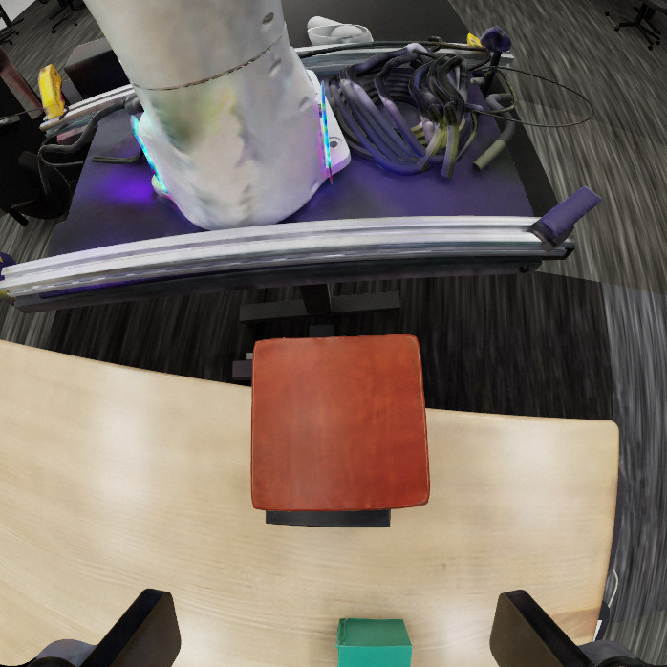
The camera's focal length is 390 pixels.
How far from the camera would you say the spot at column 385, row 592 is? Give it in cm.
Answer: 23.0 cm from the camera.
Which of the spot at column 280, row 608 and the green block at column 377, row 653 is the camera farther from?
Answer: The spot at column 280, row 608, by depth.
Which is the far one, the spot at column 207, row 423 or the spot at column 314, row 77?
Answer: The spot at column 314, row 77.
Depth to the spot at column 120, row 456, please. Give it in cm.
Answer: Roughly 26.7 cm from the viewpoint.
Depth of the spot at column 131, row 431 from the viewer? Give it in cm.
Answer: The camera is 27.4 cm from the spot at column 131, row 431.
So how far away from us is the spot at column 388, row 628 in this picture? Give it in cm.
Answer: Estimated at 20.7 cm.
need distance the green block at column 377, row 653 to the spot at column 388, row 628
Give it in cm.
Answer: About 3.0 cm.
